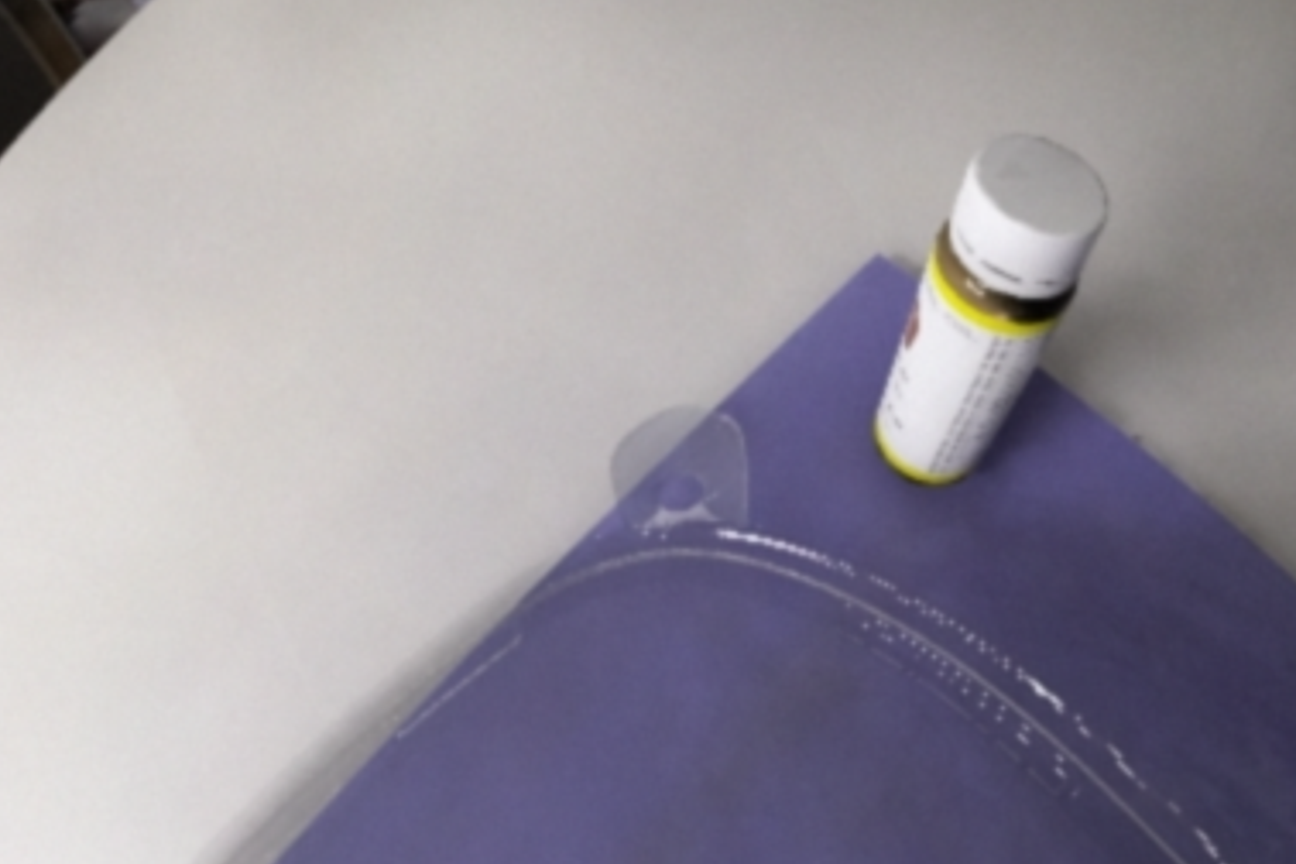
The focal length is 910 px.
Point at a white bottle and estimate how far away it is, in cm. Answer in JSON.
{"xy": [927, 437], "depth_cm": 16.4}
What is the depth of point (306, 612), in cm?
17.9
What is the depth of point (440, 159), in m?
0.225
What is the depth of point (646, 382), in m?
0.197
